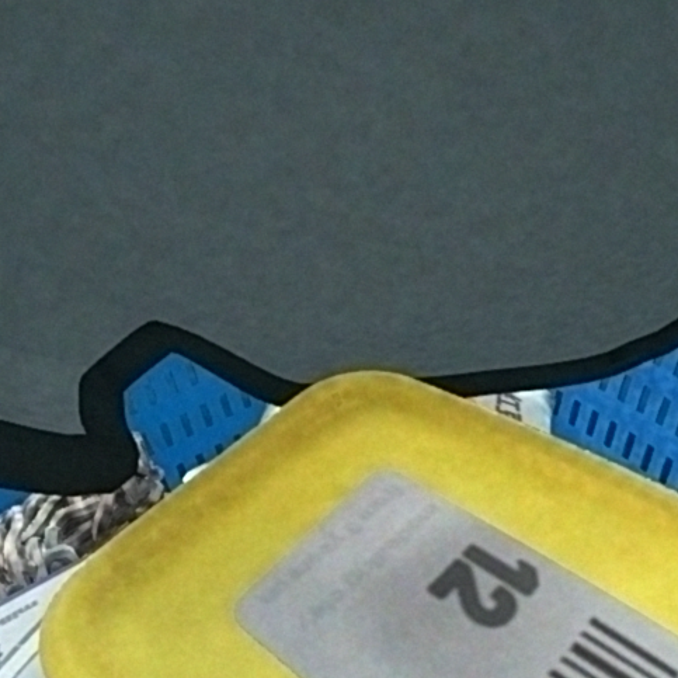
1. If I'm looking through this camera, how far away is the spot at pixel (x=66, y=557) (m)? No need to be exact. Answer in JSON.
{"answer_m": 0.15}
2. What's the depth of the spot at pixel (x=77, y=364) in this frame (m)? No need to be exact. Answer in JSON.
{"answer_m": 0.09}
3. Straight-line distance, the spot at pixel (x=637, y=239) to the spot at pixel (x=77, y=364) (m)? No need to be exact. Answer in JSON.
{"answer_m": 0.09}
